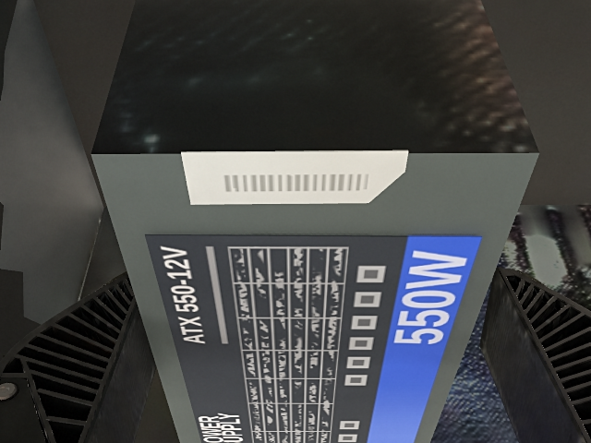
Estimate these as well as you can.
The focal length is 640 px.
Depth estimate for pixel <149, 436>, please.

9.9 inches

Which one is farther, camera-wise: pixel <36, 203> or pixel <397, 124>?

pixel <36, 203>

Find the depth of pixel <250, 439>.

7.7 inches

Pixel <388, 217> — depth?

4.8 inches

How far away from the viewer does pixel <428, 287> sit?

5.4 inches

Estimate the camera's range to pixel <257, 230>.

4.9 inches

